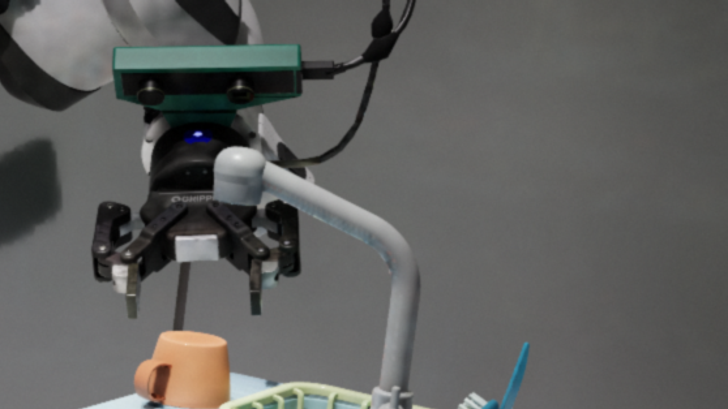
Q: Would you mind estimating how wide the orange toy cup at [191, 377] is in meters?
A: Just about 0.06 m.
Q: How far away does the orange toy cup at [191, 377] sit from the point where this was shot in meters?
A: I'd estimate 1.97 m.
